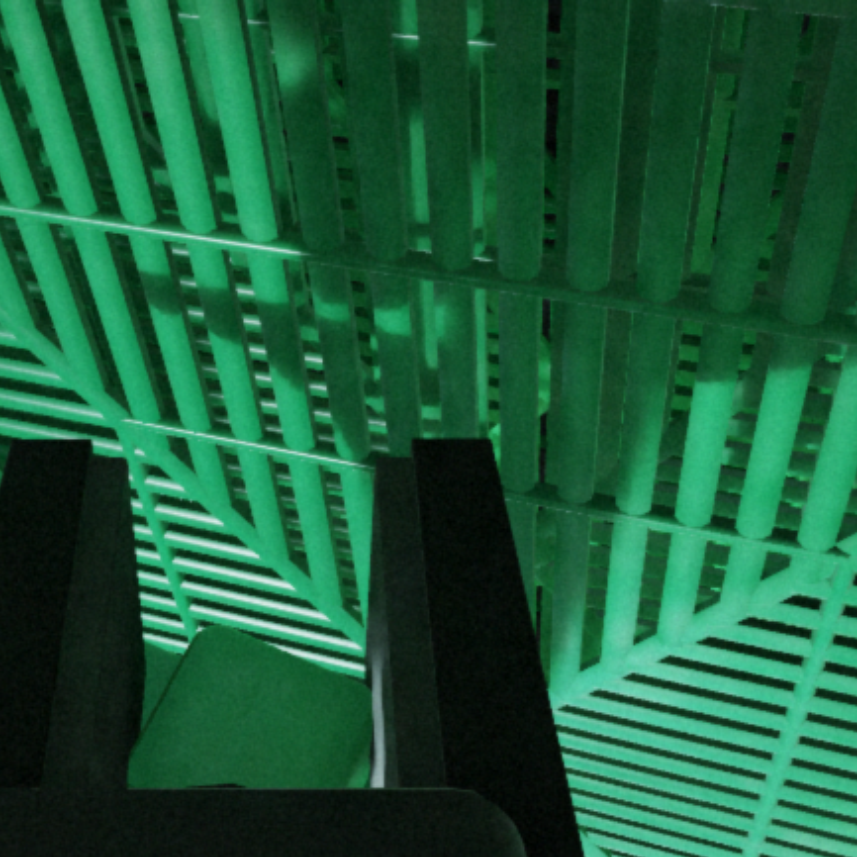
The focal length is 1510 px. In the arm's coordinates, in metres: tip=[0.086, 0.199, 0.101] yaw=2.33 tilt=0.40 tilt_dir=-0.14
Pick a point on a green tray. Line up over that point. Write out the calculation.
Green tray: at (798, 796)
Where the gripper would land: (370, 272)
Offset right in the image: about 0.067 m
Offset up in the image: about -0.087 m
Image right, in the arm's axes = (cos(yaw), sin(yaw)) = (cos(2.33), sin(2.33)) = (-0.688, 0.725)
Image up, in the arm's axes = (-sin(yaw), cos(yaw)) = (-0.725, -0.688)
Move = offset right * image right + offset up * image up = 0.067 * (-0.688, 0.725) + (-0.087) * (-0.725, -0.688) = (0.017, 0.108) m
New position = tip + move = (0.086, 0.199) + (0.017, 0.108) = (0.103, 0.307) m
Distance to move = sqrt(0.017^2 + 0.108^2) = 0.109 m
Lined up to begin with (within 0.02 m)? 0.109 >= 0.02, so no
